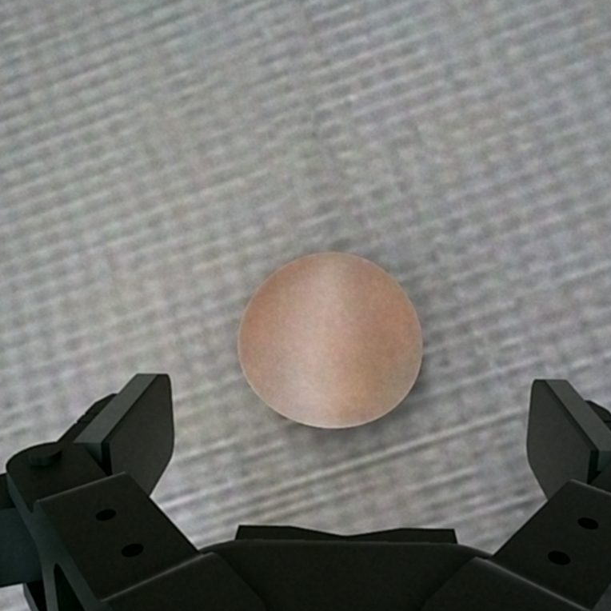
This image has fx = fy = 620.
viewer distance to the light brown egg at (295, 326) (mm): 190
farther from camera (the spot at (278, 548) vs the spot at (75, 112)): spot at (75, 112)
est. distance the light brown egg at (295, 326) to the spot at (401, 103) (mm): 123
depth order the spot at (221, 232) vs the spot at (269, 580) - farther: spot at (221, 232)
